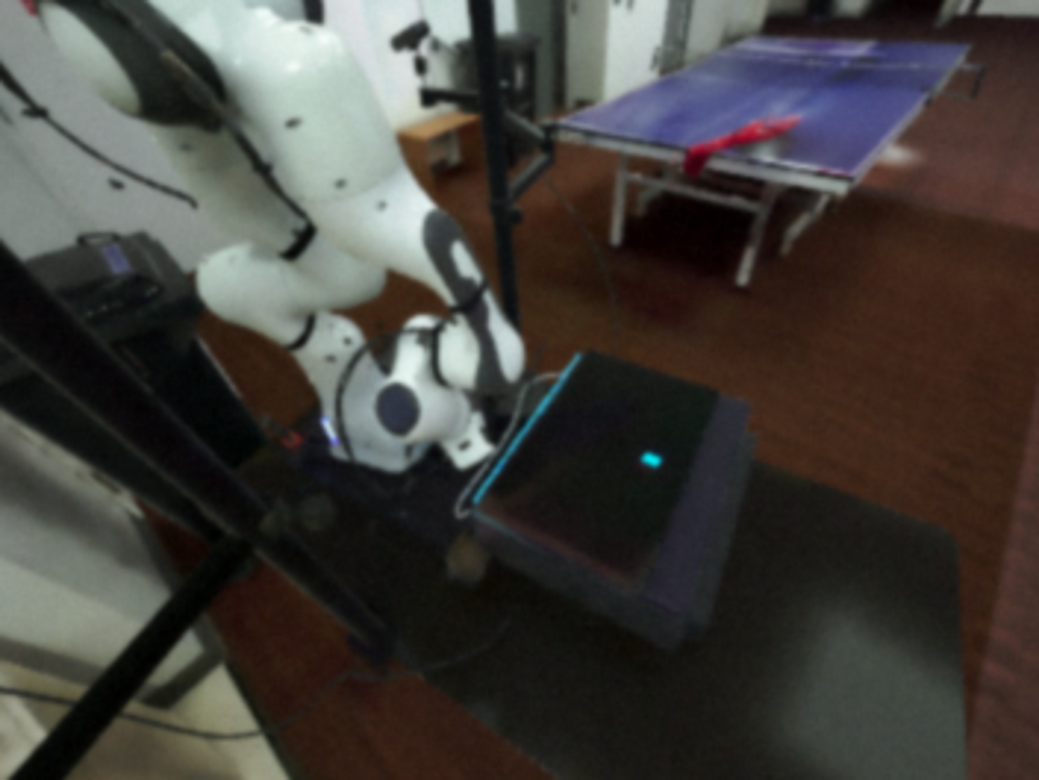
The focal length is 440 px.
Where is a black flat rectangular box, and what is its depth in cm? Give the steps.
Pixel: (637, 451)
Edges: (529, 420), (717, 514)
Size in pixels = sqrt((717 - 529)^2 + (514 - 420)^2) = 210 px
True size: about 30.3 cm
Distance from the camera = focal length * true size / size in pixels = 440 * 30.3 / 210 = 63.5 cm
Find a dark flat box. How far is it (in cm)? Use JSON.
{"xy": [593, 596], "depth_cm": 56.3}
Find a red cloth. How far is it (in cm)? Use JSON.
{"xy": [693, 160], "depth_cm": 208.9}
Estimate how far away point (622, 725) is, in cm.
57.9
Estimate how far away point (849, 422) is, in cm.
189.0
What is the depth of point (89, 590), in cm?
104.5
